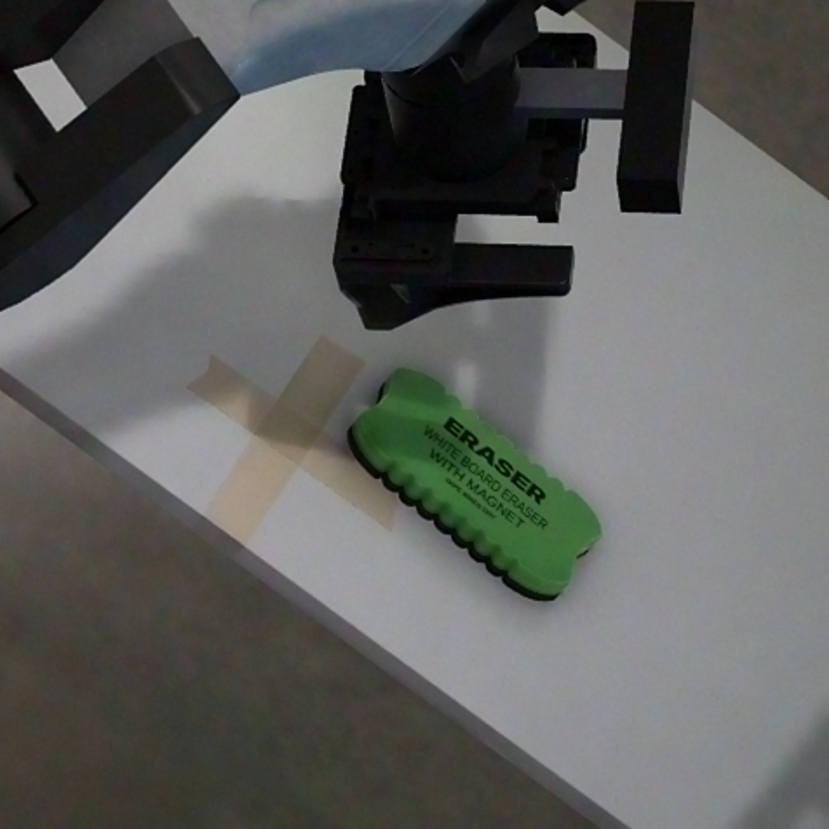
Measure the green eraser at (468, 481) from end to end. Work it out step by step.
Real size ≈ 12.0 cm
Opposite edges: (376, 406), (573, 565)
Size in the image = √((573 − 376)² + (565 − 406)²) = 253 px
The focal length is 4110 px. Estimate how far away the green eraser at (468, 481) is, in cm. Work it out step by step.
Depth = focal length × real size ÷ size in the image = 4110 × 12.0 ÷ 253 = 194.9 cm
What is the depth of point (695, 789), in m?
1.932
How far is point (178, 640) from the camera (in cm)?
274.0
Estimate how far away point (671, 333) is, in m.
2.054
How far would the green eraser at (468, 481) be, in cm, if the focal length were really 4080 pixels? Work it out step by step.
Depth = focal length × real size ÷ size in the image = 4080 × 12.0 ÷ 253 = 193.5 cm
